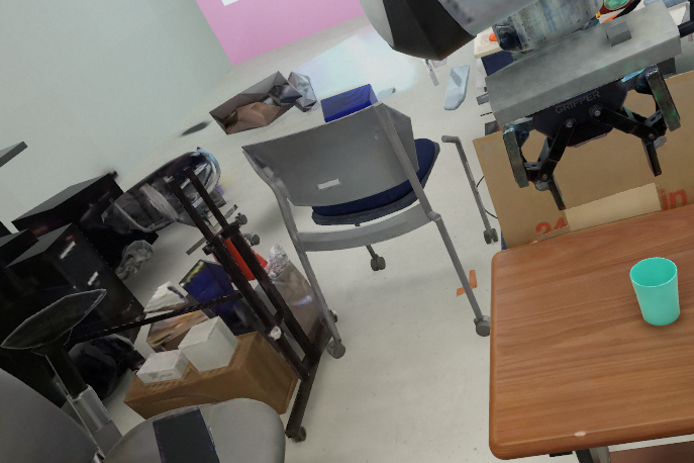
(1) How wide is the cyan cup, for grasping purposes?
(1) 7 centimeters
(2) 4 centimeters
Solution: 2
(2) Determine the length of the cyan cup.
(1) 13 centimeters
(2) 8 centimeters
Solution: 2
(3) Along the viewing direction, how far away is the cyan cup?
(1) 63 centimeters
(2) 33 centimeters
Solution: 1
